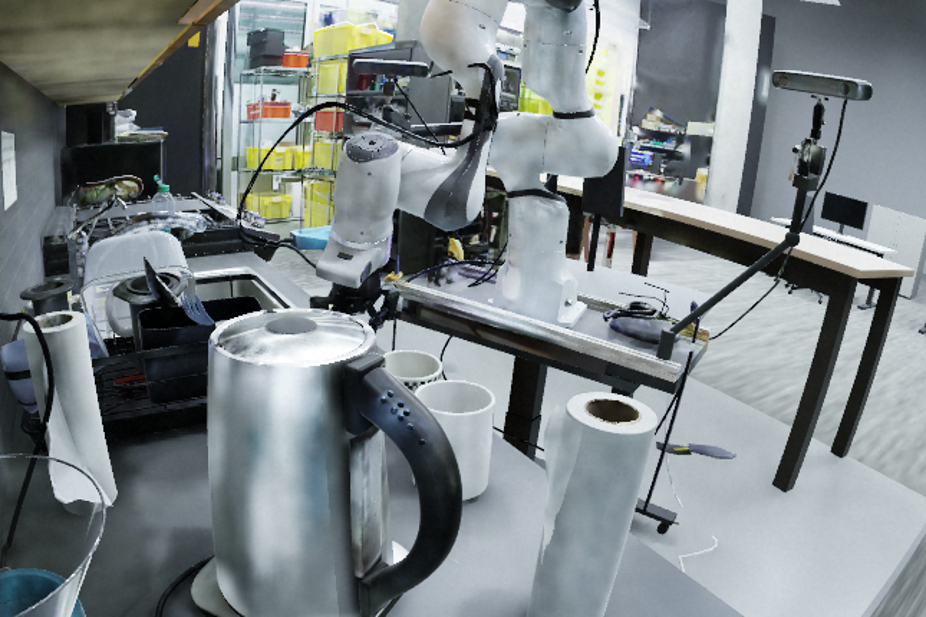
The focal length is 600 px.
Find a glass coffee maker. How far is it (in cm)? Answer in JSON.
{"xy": [16, 534], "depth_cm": 26.3}
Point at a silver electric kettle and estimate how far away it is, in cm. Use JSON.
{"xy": [322, 558], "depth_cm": 40.7}
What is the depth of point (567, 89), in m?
0.924
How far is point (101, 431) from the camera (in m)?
0.539
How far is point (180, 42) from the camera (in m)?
0.717
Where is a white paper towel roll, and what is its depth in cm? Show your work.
Position in the image: (590, 547)
Opposite edges: (545, 509), (628, 530)
Apparent size = √((628 - 545)² + (530 - 509)²) = 86 px
Physical size ≈ 6.4 cm
Distance = focal length · physical size / apparent size = 600 · 6.4 / 86 = 44.7 cm
